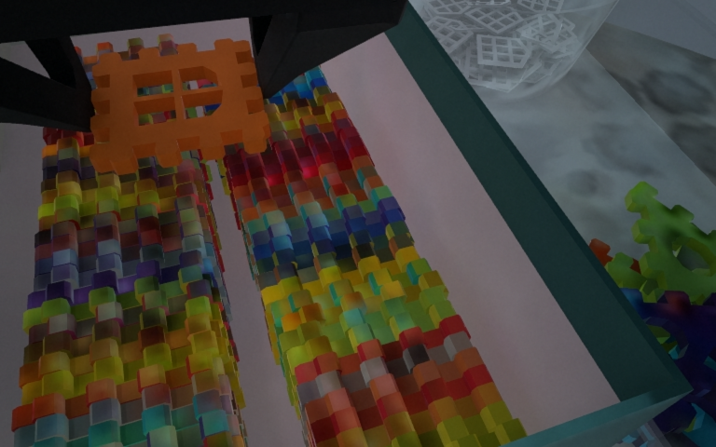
Question: Depth of the packed tile at pixel (294, 210) from the viewer in centimetres? A rough figure will do.
Answer: 17

Question: Need to know the nearer one: the spot at pixel (126, 297) or the spot at pixel (349, 70).
Answer: spot at pixel (126, 297)

Question: What's the range from the camera to the spot at pixel (650, 216) in centimetres? A rough figure will do.
Answer: 20

Question: Compute the depth of the spot at pixel (428, 345) in camera coordinates. Report lengths in centimetres. A rough figure will do.
Answer: 14

Question: Hey, which is nearer the camera, the spot at pixel (474, 103) or the spot at pixel (655, 310)?
Answer: spot at pixel (474, 103)

Question: Is the spot at pixel (162, 367) in excess of 7cm from the lens?
Answer: Yep.

Question: What is the true 3D distance from the packed tile at pixel (294, 210) to the spot at pixel (655, 310) in centimetres? A rough figure will do.
Answer: 12

